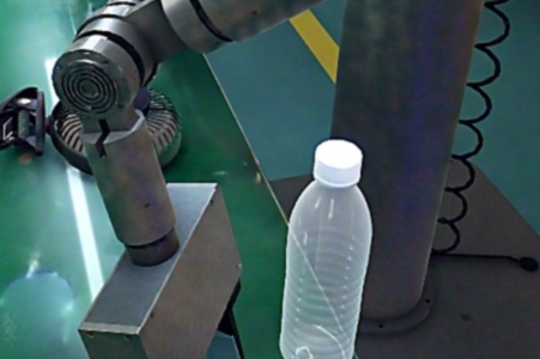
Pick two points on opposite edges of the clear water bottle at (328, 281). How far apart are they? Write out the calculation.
Real size ≈ 6.2 cm
Endpoints: (286, 275), (362, 286)
Apparent size = √((362 - 286)² + (286 - 275)²) = 77 px
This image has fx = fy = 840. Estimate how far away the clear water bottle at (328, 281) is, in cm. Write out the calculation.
Distance from the camera = focal length · real size / apparent size = 840 · 6.2 / 77 = 67.6 cm
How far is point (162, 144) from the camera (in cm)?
95.9
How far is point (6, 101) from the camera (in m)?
0.971
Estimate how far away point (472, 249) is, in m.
1.311
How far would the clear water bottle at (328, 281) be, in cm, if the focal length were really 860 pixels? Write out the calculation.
Distance from the camera = focal length · real size / apparent size = 860 · 6.2 / 77 = 69.2 cm
